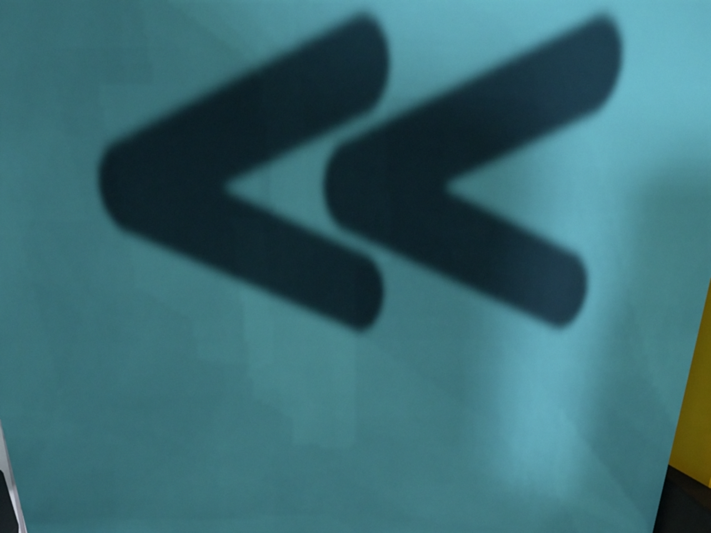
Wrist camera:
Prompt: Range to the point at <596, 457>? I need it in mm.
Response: 93 millimetres.

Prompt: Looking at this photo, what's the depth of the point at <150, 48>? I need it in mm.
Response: 70 millimetres.

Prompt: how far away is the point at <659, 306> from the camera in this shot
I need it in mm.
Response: 84 millimetres.

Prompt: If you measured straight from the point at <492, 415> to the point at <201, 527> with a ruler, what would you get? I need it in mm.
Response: 44 millimetres.

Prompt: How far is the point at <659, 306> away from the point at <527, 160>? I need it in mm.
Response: 27 millimetres.

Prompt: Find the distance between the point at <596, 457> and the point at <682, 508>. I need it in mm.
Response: 14 millimetres.

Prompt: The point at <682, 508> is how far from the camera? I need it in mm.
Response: 92 millimetres.

